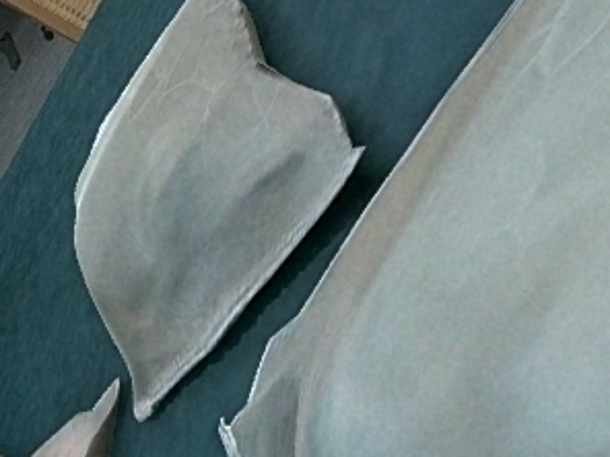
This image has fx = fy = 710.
How far is the spot at pixel 390,112 from where the picture was taken in inches? Just the number. -> 13.4
Give an estimate of the distance between the spot at pixel 139,241 and the grey frosted bag near 200,145. Answer in inches. Just the number. -> 2.5
Can you tell me whether the spot at pixel 139,241 or the spot at pixel 15,243 is closer to the camera? -> spot at pixel 139,241
I wonder if the spot at pixel 137,437 is further away from the camera than the spot at pixel 417,451. -> Yep
